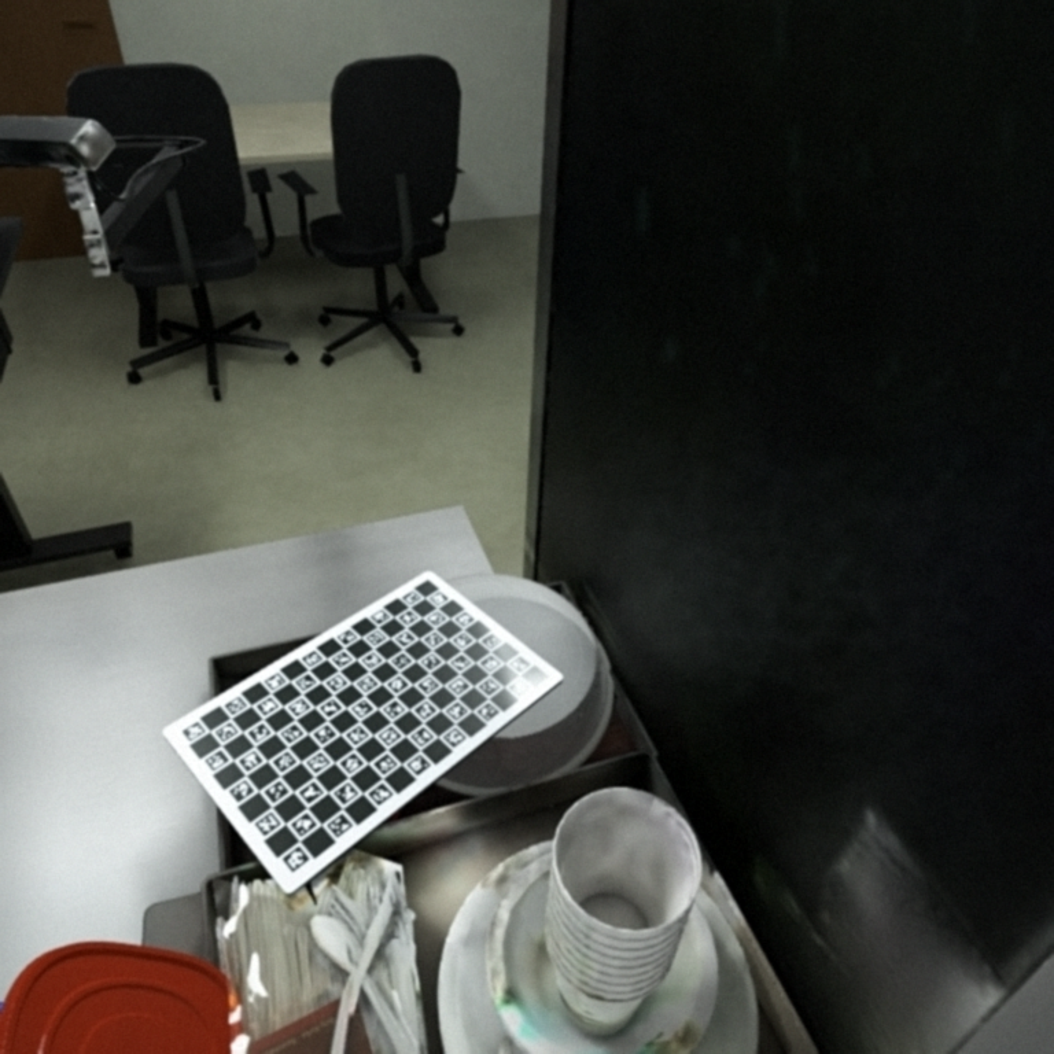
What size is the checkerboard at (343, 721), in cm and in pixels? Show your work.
Actual size: about 29.8 cm
Endpoints: (225, 815), (481, 612)
Size in the image = sqrt((481 - 225)^2 + (815 - 612)^2) = 327 px
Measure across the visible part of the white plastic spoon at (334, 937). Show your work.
Actual size: about 4.3 cm
Endpoints: (314, 917), (356, 959)
Size in the image = sqrt((356 - 314)^2 + (959 - 917)^2) = 59 px
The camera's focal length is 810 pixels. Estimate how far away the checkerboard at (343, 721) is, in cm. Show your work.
Depth = focal length * actual size / size in the image = 810 * 29.8 / 327 = 73.8 cm
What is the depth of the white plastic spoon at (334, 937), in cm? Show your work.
Depth = focal length * actual size / size in the image = 810 * 4.3 / 59 = 59.0 cm
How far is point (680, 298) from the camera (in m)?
0.587
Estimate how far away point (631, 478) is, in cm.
72.7
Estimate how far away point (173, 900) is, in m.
0.649
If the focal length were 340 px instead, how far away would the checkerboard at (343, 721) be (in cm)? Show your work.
Depth = focal length * actual size / size in the image = 340 * 29.8 / 327 = 31.0 cm
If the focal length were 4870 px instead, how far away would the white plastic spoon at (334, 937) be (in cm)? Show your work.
Depth = focal length * actual size / size in the image = 4870 * 4.3 / 59 = 354.9 cm
